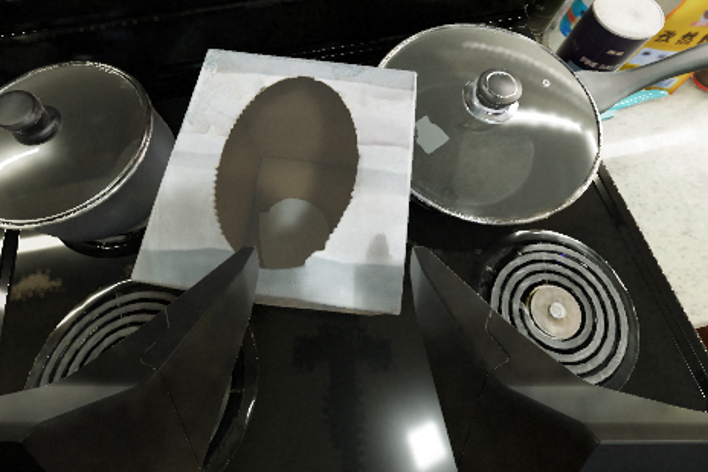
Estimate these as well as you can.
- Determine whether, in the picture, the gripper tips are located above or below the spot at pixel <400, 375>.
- Above
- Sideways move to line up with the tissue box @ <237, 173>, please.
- 0.045 metres left
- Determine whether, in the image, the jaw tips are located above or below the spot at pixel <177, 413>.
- Above
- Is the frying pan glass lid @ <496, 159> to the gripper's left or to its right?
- Right
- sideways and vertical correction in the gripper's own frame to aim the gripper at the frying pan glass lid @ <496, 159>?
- 0.156 metres right; 0.063 metres down
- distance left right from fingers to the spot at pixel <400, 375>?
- 0.060 metres right
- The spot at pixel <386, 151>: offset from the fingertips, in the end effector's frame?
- 0.023 metres right; 0.015 metres up; 0.059 metres forward
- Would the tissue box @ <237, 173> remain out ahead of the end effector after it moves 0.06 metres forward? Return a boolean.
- False
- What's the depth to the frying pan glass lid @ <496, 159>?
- 0.349 metres
